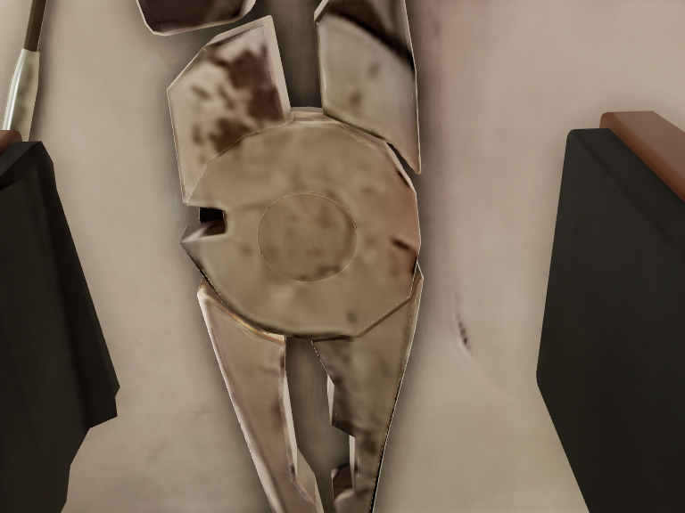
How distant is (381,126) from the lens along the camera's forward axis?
3.10 inches

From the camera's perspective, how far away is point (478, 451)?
108 millimetres

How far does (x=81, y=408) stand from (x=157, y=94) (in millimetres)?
41

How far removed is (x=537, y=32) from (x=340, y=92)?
0.091ft

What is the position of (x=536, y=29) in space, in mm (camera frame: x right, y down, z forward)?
(23, -27, 89)

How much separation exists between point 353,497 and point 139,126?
0.055 metres

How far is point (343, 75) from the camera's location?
0.077 meters

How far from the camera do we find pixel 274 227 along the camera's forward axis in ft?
0.270

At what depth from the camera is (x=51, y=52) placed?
3.49 inches

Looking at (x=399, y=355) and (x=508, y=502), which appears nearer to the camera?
(x=399, y=355)

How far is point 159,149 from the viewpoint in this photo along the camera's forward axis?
9.3cm

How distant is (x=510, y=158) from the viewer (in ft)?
0.309

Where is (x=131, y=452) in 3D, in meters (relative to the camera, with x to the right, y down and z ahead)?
(-0.030, 0.028, 0.107)

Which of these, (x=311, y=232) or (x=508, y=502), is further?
(x=508, y=502)

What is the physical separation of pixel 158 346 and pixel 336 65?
0.154 ft

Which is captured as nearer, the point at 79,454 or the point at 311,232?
the point at 311,232

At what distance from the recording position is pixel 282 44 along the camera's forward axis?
89 millimetres

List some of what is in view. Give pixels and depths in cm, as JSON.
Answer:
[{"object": "brown handled pliers", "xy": [303, 263], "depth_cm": 8.4}]
